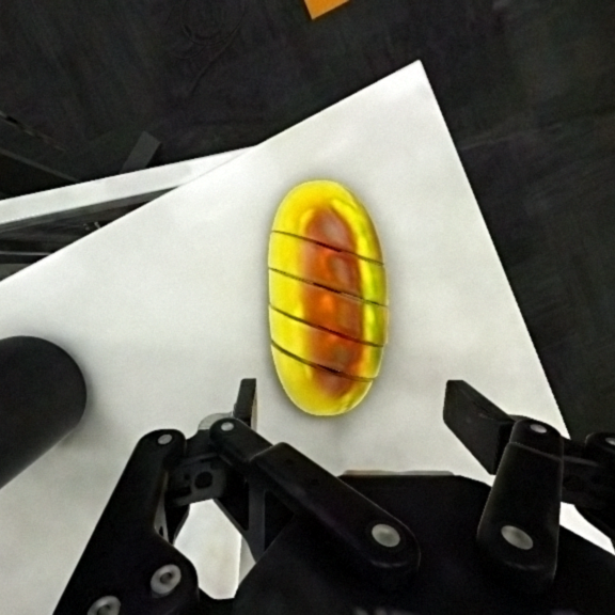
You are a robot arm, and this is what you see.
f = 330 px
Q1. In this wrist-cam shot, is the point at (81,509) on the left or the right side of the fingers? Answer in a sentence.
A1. Pretty sure it's left.

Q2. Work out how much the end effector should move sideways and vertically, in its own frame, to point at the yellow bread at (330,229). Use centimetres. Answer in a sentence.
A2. The gripper should go 0.4 cm left and 7.6 cm up.

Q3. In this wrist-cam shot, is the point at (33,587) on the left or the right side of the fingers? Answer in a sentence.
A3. Pretty sure it's left.

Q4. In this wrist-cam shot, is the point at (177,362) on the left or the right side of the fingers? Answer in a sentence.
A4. Pretty sure it's left.

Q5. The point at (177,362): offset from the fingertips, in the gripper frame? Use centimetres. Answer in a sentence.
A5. In the gripper's own frame, the offset from the fingertips to the point at (177,362) is 10.7 cm left, 1.7 cm down and 6.8 cm forward.

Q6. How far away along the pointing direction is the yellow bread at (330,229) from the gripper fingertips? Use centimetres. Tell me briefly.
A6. 4.6 cm forward.

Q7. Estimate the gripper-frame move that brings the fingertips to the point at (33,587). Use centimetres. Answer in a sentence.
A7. The fingertips will meet the point at (33,587) after a gripper-frame move of 22.9 cm left, 20.3 cm down and 5.0 cm forward.

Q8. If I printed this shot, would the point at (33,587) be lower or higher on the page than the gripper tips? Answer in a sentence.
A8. The point at (33,587) is lower in the shot.

